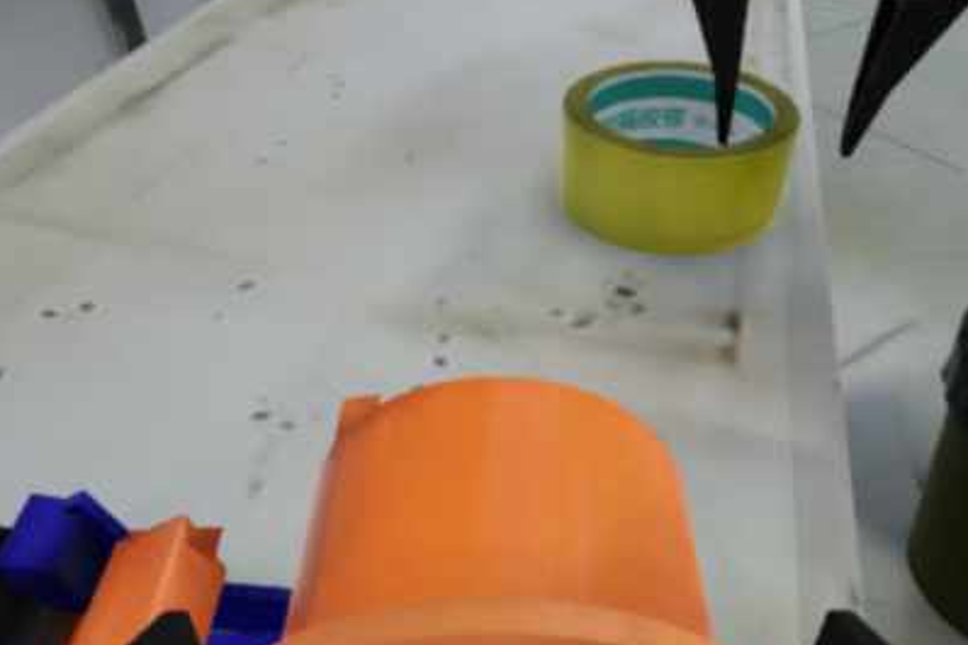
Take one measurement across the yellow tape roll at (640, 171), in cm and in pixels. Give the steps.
Physical span ≈ 9.1 cm
Edges: (559, 158), (790, 158)
Apparent span = 790 − 559 = 231 px
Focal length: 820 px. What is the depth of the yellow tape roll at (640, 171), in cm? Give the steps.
Distance = focal length × physical span / apparent span = 820 × 9.1 / 231 = 32.3 cm
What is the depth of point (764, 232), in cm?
34.1
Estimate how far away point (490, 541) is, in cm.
11.6
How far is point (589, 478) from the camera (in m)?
0.129
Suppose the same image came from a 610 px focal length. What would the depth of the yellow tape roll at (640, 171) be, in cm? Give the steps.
Distance = focal length × physical span / apparent span = 610 × 9.1 / 231 = 24.0 cm
